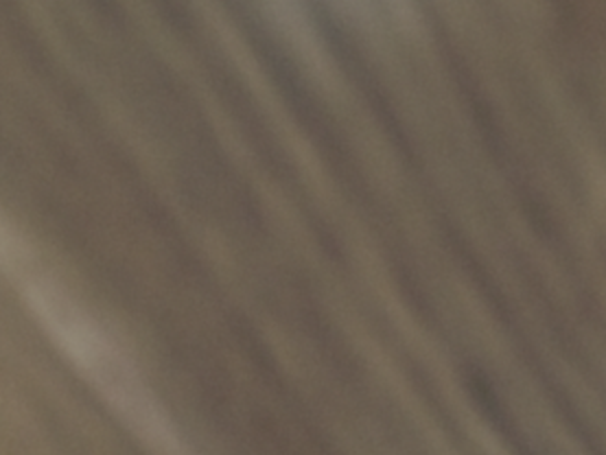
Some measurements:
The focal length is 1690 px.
depth of point (493, 42)
(in cm)
About 14.5 centimetres.
What's the straight distance from point (434, 197) over to point (51, 204), in cm?
About 3.4 centimetres.
Estimate depth: point (254, 40). (in cm)
About 14.3 centimetres.
i need the depth for point (434, 230)
(in cm)
About 15.4 centimetres.
Work out how far point (434, 197) is from the camera's viewpoint. (in cm)
About 15.2 centimetres.
